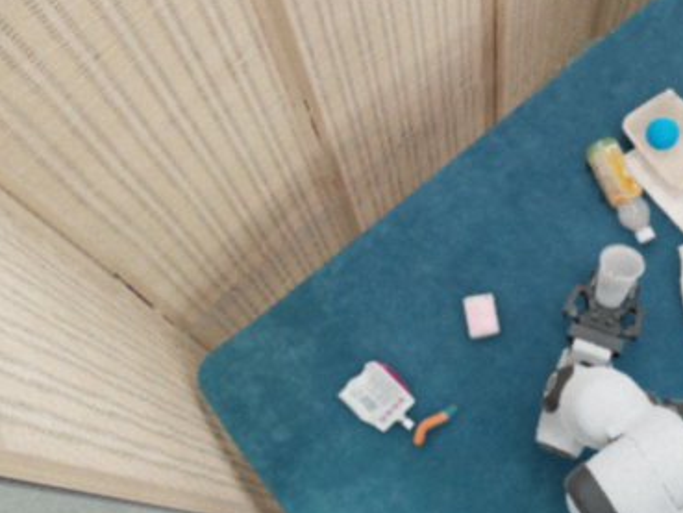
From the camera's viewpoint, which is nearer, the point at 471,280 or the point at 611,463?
the point at 611,463

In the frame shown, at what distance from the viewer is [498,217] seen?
1953 mm

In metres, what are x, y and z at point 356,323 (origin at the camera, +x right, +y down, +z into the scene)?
(0.029, 0.129, 1.929)

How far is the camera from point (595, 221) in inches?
75.77

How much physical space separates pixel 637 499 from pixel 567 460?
0.626m

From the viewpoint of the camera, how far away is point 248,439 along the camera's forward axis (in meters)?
1.891

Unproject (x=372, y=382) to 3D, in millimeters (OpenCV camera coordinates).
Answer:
(59, 236, 1866)

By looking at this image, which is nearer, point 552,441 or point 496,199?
point 552,441

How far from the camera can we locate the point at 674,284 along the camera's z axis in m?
1.868

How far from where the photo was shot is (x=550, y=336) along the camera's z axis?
1871mm

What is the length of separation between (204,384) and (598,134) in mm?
923

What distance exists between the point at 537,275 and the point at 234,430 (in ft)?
2.141

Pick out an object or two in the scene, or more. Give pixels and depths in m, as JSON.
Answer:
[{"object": "clear bottle", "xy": [624, 189], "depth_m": 1.872}, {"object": "white container", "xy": [620, 273], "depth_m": 1.808}, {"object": "beige rectangular food container", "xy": [676, 163], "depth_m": 1.925}]

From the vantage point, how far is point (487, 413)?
1845 mm

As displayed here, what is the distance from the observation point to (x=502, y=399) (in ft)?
6.066

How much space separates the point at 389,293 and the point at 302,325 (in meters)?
0.181

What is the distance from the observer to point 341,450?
186.1 cm

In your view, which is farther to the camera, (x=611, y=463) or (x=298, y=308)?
(x=298, y=308)
